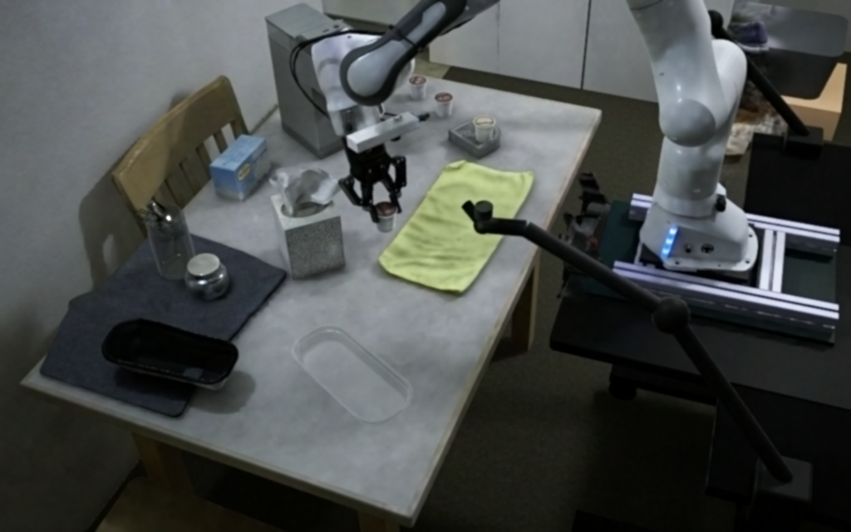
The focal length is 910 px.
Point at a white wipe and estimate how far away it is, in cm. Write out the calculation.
Position in the image: (326, 184)
Edge pixels: (280, 195), (334, 178)
Size in pixels = √((334 − 280)² + (195 − 178)²) = 57 px
Actual size ≈ 10.7 cm
Depth = focal length × actual size / size in pixels = 910 × 10.7 / 57 = 170.8 cm
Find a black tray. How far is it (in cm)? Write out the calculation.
Position in the image: (127, 342)
Edge pixels: (164, 377), (175, 326)
Size in pixels = √((175 − 164)² + (377 − 326)²) = 52 px
Actual size ≈ 9.2 cm
Depth = focal length × actual size / size in pixels = 910 × 9.2 / 52 = 161.0 cm
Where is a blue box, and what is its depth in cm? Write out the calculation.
Position in the image: (242, 174)
Edge pixels: (215, 192), (266, 143)
Size in pixels = √((266 − 215)² + (192 − 143)²) = 71 px
Actual size ≈ 15.6 cm
Depth = focal length × actual size / size in pixels = 910 × 15.6 / 71 = 199.9 cm
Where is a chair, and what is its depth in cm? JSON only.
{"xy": [141, 160], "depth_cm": 190.0}
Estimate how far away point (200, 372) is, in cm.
160.7
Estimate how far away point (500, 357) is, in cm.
263.2
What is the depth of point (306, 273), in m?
1.790
